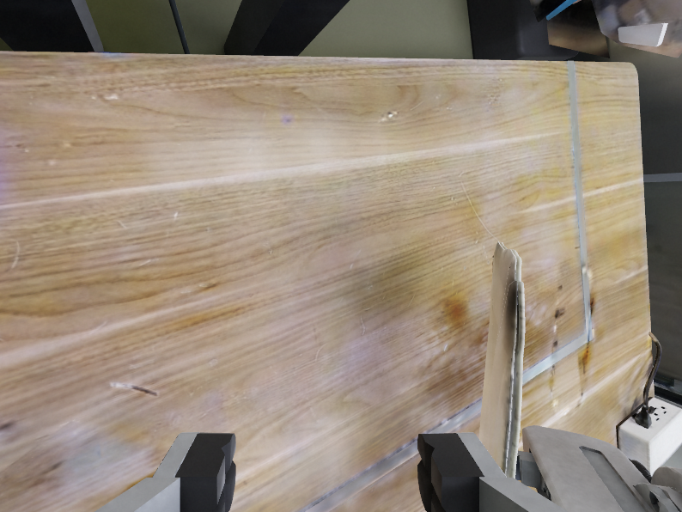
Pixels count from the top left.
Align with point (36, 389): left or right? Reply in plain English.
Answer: With respect to the fingers, point (36, 389) is located on the left.
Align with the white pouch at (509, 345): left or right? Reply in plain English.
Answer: With respect to the fingers, the white pouch at (509, 345) is located on the right.
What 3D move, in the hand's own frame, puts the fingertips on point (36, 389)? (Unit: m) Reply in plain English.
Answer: Measured from the fingertips in the tool frame, point (36, 389) lies 0.212 m left, 0.067 m down and 0.155 m forward.
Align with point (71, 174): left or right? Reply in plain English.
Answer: With respect to the fingers, point (71, 174) is located on the left.
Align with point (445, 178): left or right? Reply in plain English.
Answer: With respect to the fingers, point (445, 178) is located on the right.
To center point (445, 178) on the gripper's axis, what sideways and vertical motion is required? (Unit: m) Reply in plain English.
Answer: To line the gripper up with point (445, 178) in its own frame, it should move 0.162 m right and 0.108 m up.
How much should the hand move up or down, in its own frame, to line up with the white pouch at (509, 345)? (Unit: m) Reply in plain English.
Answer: The up/down offset of the white pouch at (509, 345) from the tool axis, in the gripper frame, is 0.022 m down.
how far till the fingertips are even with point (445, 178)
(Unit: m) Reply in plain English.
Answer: The approach depth from the fingertips to point (445, 178) is about 0.324 m.
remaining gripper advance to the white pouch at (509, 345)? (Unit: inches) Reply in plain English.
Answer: The remaining forward travel before the fingers are even with the white pouch at (509, 345) is 5.0 in.
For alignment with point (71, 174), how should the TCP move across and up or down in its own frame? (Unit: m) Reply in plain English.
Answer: To line the gripper up with point (71, 174) in its own frame, it should move 0.190 m left and 0.095 m up.
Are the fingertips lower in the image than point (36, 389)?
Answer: Yes.
